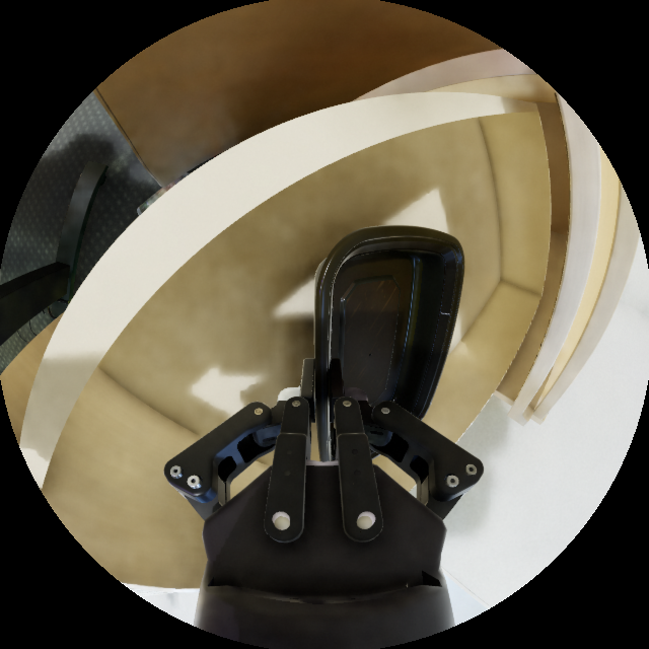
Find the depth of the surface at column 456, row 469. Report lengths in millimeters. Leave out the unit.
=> 64
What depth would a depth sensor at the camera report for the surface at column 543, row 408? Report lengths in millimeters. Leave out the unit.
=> 179
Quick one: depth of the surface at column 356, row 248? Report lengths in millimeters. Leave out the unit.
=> 108
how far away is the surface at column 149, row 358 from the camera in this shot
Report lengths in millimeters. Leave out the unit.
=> 110
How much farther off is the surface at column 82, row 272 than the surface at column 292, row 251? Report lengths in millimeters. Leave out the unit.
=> 229
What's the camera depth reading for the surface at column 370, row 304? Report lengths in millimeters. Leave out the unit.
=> 177
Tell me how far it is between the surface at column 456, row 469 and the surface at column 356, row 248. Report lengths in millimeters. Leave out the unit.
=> 108
